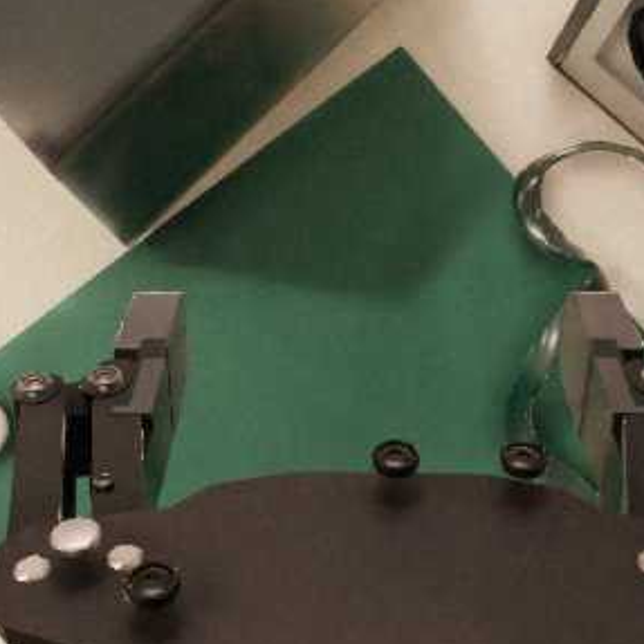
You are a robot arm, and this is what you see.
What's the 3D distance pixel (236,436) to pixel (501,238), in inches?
Approximately 4.4 in.

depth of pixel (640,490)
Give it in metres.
Roughly 0.144 m.

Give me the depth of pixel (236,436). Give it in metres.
About 0.373 m from the camera.

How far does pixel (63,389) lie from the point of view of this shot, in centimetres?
16.5 cm from the camera.

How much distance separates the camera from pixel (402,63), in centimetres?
Somewhere near 39.7 cm.

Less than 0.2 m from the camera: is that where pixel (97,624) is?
yes

